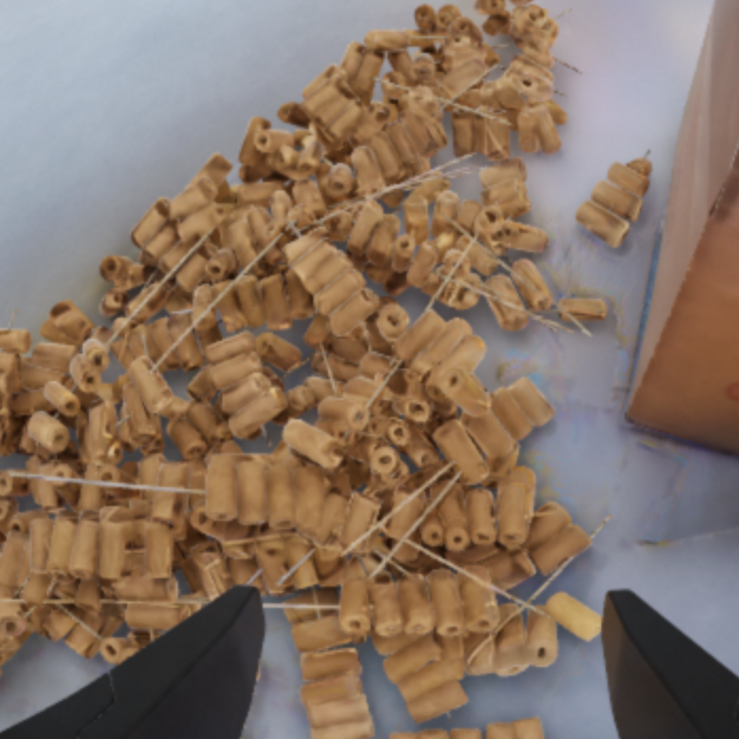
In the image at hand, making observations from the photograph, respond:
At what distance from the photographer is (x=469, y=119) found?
63.5 centimetres

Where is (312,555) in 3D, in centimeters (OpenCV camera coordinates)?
(-4.1, 12.6, 45.4)

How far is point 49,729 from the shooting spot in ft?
0.231

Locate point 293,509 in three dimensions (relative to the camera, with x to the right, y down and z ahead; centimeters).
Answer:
(-5.0, 9.0, 43.8)

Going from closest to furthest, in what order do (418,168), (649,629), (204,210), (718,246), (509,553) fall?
(649,629) < (718,246) < (509,553) < (204,210) < (418,168)

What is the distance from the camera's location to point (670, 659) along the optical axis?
82 millimetres

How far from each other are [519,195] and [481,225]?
6.7 cm

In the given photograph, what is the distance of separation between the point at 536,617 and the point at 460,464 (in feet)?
0.380

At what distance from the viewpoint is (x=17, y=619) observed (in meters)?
0.436

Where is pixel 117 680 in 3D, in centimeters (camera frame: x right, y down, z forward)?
(-3.5, 4.2, 8.3)

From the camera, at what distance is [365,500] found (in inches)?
17.36

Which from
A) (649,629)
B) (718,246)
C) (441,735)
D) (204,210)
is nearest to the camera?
(649,629)

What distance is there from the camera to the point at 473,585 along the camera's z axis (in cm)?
42.6

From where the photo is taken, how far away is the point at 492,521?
43.8 cm

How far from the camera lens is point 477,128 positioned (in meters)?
0.645

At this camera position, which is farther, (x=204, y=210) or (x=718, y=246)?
(x=204, y=210)

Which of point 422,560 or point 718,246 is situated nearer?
point 718,246

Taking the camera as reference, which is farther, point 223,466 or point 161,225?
point 161,225

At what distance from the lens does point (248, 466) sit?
0.441m

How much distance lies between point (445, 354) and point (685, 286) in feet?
0.588

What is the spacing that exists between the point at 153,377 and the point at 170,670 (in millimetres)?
427

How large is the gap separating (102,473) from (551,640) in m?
0.329

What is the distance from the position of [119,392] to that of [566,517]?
37.1 cm
